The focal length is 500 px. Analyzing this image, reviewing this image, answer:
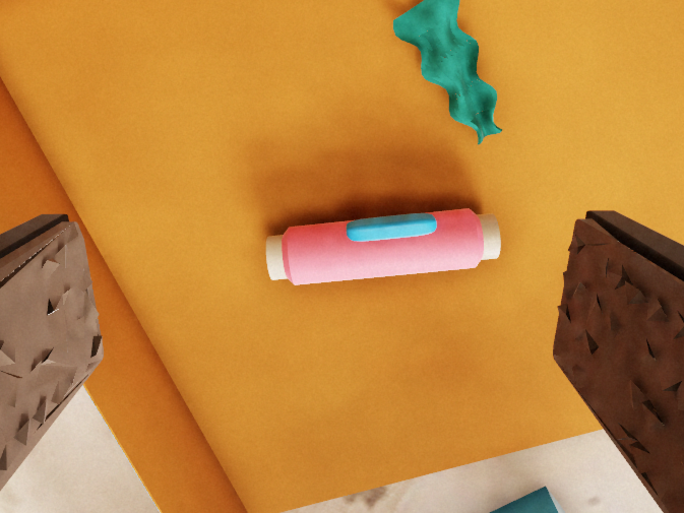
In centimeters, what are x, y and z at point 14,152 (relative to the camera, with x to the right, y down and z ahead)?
(-8.5, -2.7, 12.7)

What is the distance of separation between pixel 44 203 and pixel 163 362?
62mm

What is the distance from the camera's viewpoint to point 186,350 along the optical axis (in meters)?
0.16

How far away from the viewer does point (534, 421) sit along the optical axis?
172mm

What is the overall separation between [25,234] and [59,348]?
17 mm

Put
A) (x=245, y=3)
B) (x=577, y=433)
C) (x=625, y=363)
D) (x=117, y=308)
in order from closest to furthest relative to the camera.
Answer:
(x=625, y=363) → (x=245, y=3) → (x=117, y=308) → (x=577, y=433)

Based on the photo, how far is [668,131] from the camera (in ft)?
0.45

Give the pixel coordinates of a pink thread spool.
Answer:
[399,248]

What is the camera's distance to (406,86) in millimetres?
132

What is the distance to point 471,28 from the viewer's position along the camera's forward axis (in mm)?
127

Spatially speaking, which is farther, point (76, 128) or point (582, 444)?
point (582, 444)

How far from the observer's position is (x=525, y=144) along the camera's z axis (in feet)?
0.45

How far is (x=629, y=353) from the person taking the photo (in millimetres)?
63

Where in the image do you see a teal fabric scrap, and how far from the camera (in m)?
(433, 30), 0.123 m

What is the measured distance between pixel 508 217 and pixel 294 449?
10.7 cm

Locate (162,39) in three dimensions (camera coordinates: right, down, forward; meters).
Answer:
(-0.047, -0.056, 0.127)

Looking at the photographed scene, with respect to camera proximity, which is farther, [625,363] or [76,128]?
[76,128]

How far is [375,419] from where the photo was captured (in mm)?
172

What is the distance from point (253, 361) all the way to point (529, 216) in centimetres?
9.6
